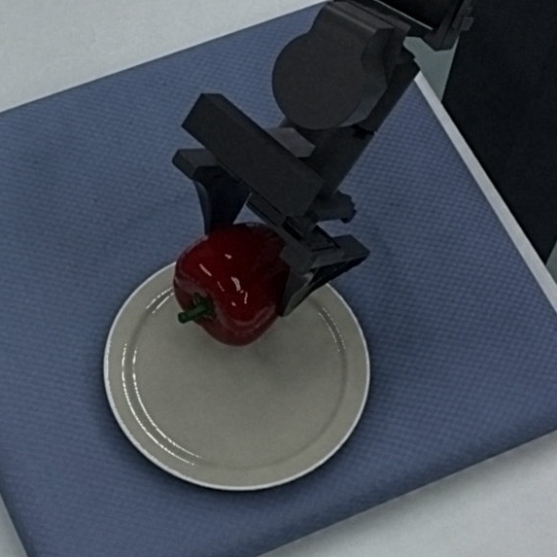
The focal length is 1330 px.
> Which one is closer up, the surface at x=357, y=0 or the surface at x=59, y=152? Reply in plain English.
Comparing how far the surface at x=357, y=0 and the surface at x=59, y=152 are from the camera, the nearer is the surface at x=357, y=0.
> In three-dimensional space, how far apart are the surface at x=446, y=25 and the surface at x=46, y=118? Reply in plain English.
The actual distance between the surface at x=446, y=25 and the surface at x=46, y=118 is close to 39.5 cm.
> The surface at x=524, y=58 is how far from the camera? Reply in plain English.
From the lens, the surface at x=524, y=58 is about 141.4 cm away.
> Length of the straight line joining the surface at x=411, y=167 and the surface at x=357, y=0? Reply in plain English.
The direct distance between the surface at x=411, y=167 and the surface at x=357, y=0 works out to 25.3 cm.
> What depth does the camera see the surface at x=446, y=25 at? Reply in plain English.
The depth of the surface at x=446, y=25 is 82.9 cm.
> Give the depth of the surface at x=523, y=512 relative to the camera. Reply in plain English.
The image puts the surface at x=523, y=512 at a depth of 99.7 cm.
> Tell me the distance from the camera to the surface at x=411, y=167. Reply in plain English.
The surface at x=411, y=167 sits 108.6 cm from the camera.
